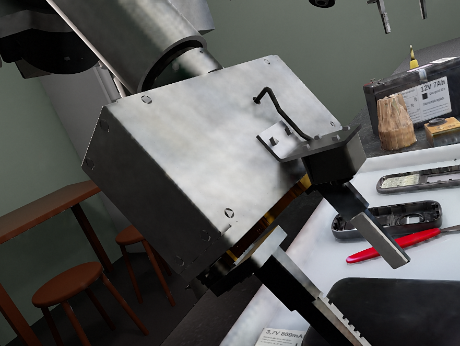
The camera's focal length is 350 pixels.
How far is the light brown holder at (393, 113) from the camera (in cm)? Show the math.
Actual span ≈ 8.3 cm
Opposite edges: (388, 96), (399, 149)
Apparent span = √((399 - 388)² + (149 - 96)²) = 54 px
Depth = focal length · actual span / apparent span = 350 · 8.3 / 54 = 53.8 cm
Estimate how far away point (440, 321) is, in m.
0.18
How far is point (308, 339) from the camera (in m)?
0.20
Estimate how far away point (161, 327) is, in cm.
189.1
